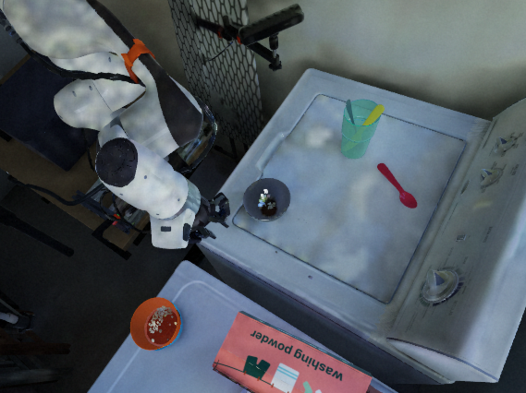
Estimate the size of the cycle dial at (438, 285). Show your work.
Physical size ≈ 5.8 cm
Endpoints: (424, 284), (453, 286)
Apparent size = √((453 − 424)² + (286 − 284)²) = 29 px
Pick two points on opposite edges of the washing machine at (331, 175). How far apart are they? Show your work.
Physical size ≈ 43.8 cm
Endpoints: (278, 149), (427, 223)
Apparent size = √((427 − 278)² + (223 − 149)²) = 166 px
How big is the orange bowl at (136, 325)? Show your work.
Physical size ≈ 11.5 cm
Endpoints: (131, 335), (177, 312)
Apparent size = √((177 − 131)² + (335 − 312)²) = 51 px
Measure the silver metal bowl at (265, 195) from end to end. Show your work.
Physical size ≈ 12.1 cm
Endpoints: (243, 200), (290, 200)
Apparent size = 290 − 243 = 47 px
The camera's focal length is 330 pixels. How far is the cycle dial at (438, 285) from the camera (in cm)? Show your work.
Depth = focal length × physical size ÷ apparent size = 330 × 5.8 ÷ 29 = 66.0 cm
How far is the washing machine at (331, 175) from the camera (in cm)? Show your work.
Depth = focal length × physical size ÷ apparent size = 330 × 43.8 ÷ 166 = 87.1 cm
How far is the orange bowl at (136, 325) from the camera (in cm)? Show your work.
Depth = focal length × physical size ÷ apparent size = 330 × 11.5 ÷ 51 = 74.4 cm
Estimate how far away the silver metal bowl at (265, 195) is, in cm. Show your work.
Depth = focal length × physical size ÷ apparent size = 330 × 12.1 ÷ 47 = 85.0 cm
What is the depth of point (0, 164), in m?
1.400
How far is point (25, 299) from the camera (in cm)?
196.1
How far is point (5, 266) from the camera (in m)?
2.081
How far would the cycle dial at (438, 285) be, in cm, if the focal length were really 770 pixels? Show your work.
Depth = focal length × physical size ÷ apparent size = 770 × 5.8 ÷ 29 = 154.0 cm
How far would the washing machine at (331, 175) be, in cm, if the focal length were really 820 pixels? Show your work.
Depth = focal length × physical size ÷ apparent size = 820 × 43.8 ÷ 166 = 216.4 cm
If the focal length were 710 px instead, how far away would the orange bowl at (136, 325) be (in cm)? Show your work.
Depth = focal length × physical size ÷ apparent size = 710 × 11.5 ÷ 51 = 160.1 cm
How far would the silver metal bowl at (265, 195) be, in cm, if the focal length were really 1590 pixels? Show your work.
Depth = focal length × physical size ÷ apparent size = 1590 × 12.1 ÷ 47 = 409.3 cm
